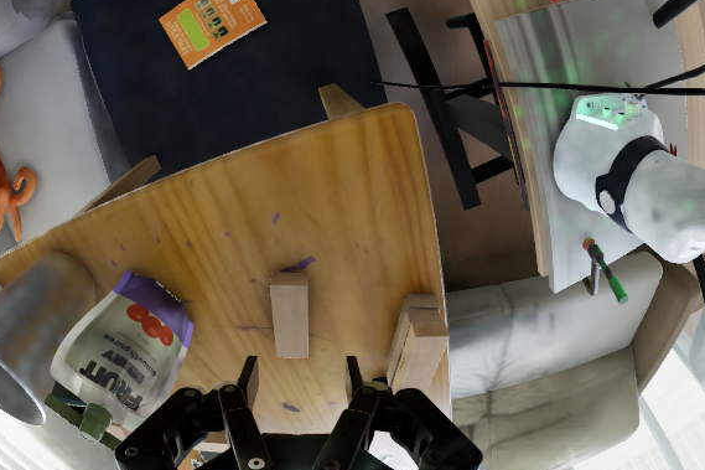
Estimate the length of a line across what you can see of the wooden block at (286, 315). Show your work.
True span: about 2.5 cm
Endpoints: (272, 315), (308, 315)
Apparent span = 308 - 272 = 36 px
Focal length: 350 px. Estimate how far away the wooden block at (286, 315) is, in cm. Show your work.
Depth = focal length * true span / apparent span = 350 * 2.5 / 36 = 24.3 cm
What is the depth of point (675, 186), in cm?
21.0
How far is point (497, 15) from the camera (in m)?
0.35
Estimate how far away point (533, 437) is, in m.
1.14
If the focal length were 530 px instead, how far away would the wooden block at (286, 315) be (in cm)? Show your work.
Depth = focal length * true span / apparent span = 530 * 2.5 / 36 = 36.8 cm
